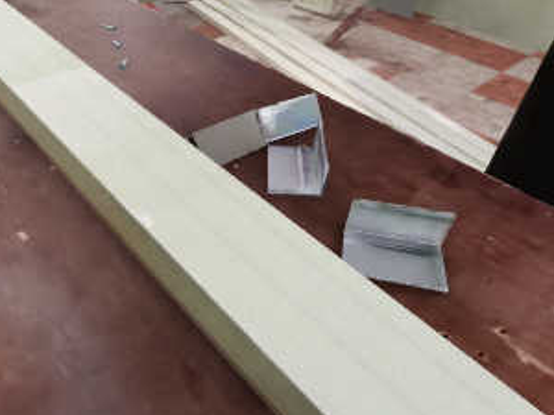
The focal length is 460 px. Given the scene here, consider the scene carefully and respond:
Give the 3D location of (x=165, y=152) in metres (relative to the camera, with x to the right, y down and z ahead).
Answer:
(-0.074, -0.033, 0.277)

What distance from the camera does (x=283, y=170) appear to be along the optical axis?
0.338m

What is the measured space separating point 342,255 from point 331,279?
2.48 inches

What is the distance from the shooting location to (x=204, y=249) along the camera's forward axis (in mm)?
220

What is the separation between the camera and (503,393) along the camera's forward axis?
0.183m

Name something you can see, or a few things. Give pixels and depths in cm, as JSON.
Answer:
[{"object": "bundled bar", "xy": [436, 130], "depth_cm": 191.5}]

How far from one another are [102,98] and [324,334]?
0.766 ft

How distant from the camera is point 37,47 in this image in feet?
1.224

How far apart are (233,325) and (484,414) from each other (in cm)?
9.9

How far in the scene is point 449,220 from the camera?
0.920 feet

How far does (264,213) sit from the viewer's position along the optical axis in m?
0.245

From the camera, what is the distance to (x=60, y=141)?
0.910 ft

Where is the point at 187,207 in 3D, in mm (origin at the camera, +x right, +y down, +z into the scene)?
(-52, 1, 242)

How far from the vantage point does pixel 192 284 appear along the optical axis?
20.9cm
